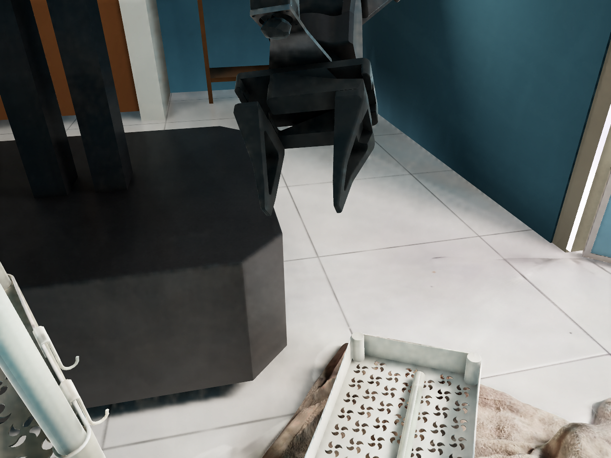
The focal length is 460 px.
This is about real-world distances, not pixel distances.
The direct distance between the spot at pixel (157, 109) and the spot at pixel (599, 107) works out to 66.0 inches.
Relative to the camera, the spot at pixel (563, 343) sits at a depth of 30.6 inches.
The estimated depth of the white perforated shelf at (451, 365) from the camera is 26.3 inches.
Comparing how far the spot at pixel (443, 146) and the spot at pixel (58, 215) are from the camera, the farther is the spot at pixel (443, 146).
Measured point to point, the spot at pixel (58, 215) and the white perforated shelf at (451, 365) are 24.6 inches apart.
Of the spot at pixel (194, 117) and the spot at pixel (602, 187), the more distant from the viewpoint is the spot at pixel (194, 117).
